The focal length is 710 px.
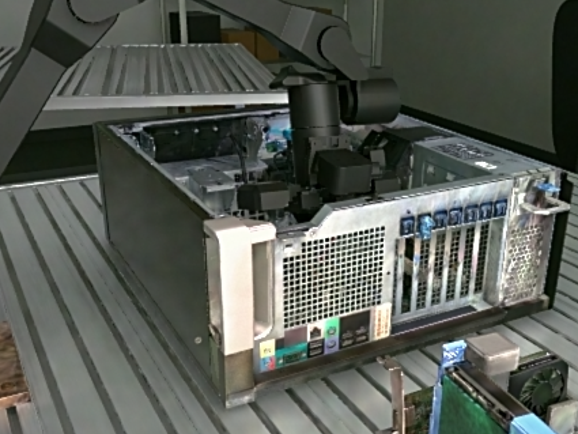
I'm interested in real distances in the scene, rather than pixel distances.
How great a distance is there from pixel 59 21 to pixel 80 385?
33.8 cm

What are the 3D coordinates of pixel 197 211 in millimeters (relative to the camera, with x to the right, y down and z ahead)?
(-81, -5, 638)

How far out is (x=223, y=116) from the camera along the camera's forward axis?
1010 millimetres

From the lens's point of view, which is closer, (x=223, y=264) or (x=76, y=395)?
(x=223, y=264)

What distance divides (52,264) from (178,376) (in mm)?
341

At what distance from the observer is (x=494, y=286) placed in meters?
0.79

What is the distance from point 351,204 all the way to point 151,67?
80.60 inches

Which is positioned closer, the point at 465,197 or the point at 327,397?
the point at 327,397

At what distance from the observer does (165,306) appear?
79.0 centimetres

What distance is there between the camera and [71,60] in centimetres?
64.4

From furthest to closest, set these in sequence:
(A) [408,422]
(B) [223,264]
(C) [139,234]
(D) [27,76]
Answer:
(C) [139,234], (D) [27,76], (B) [223,264], (A) [408,422]

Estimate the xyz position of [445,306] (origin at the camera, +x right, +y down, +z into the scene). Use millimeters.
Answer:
(176, 101, 784)

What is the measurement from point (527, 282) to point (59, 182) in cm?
85.3

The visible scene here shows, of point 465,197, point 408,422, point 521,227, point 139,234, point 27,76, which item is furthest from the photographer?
point 139,234

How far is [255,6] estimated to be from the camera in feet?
2.34

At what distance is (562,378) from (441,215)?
0.667 ft

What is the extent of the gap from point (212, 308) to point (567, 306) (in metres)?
0.45

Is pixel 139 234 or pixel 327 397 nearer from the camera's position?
pixel 327 397

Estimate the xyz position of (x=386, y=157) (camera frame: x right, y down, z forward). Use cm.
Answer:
(12.7, -7.8, 91.5)

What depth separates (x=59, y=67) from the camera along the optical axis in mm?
645

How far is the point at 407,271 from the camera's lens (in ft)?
2.85

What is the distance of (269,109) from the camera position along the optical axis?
3.454ft

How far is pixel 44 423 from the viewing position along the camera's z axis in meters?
0.63
